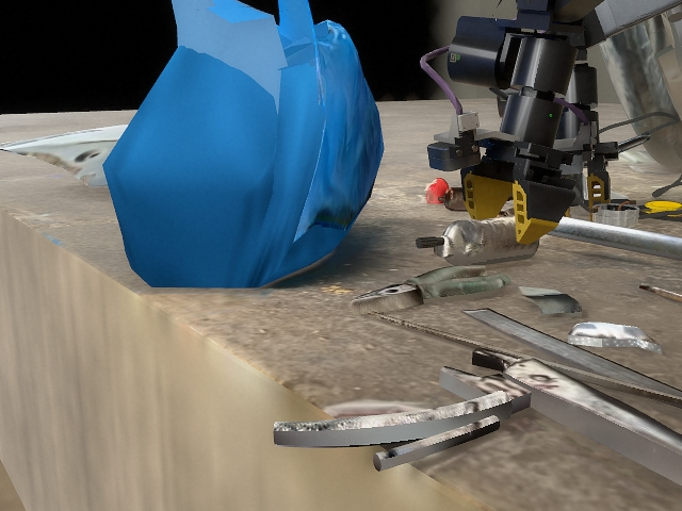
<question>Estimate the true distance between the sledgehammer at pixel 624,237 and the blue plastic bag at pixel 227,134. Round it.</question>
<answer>0.44 meters</answer>
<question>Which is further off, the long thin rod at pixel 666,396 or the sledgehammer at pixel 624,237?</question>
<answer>the sledgehammer</answer>
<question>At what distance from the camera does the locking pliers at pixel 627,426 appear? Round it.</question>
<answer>0.40 meters</answer>
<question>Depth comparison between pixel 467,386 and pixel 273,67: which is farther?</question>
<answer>pixel 273,67</answer>
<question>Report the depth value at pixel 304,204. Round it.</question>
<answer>0.68 meters</answer>
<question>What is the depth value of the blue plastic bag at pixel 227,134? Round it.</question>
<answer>0.69 meters</answer>
